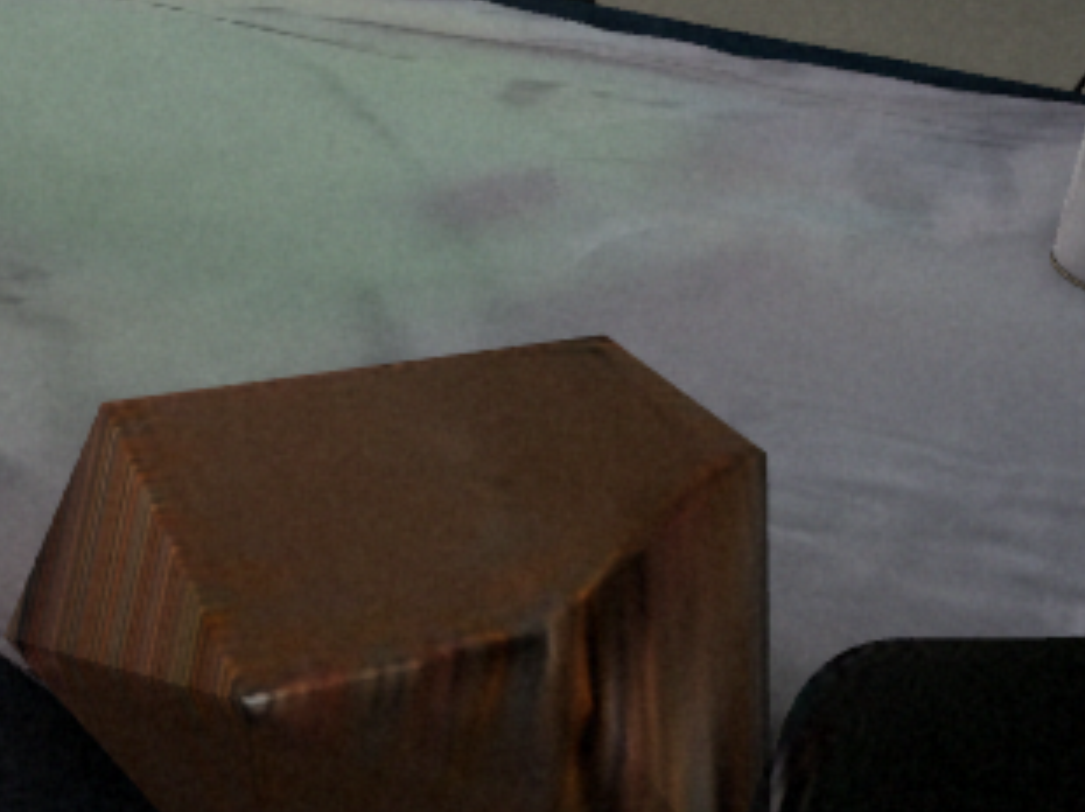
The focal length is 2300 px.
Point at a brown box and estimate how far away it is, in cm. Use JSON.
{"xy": [425, 638], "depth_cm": 42.0}
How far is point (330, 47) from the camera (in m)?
0.951
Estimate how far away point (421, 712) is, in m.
0.414
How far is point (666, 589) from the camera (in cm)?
46.4
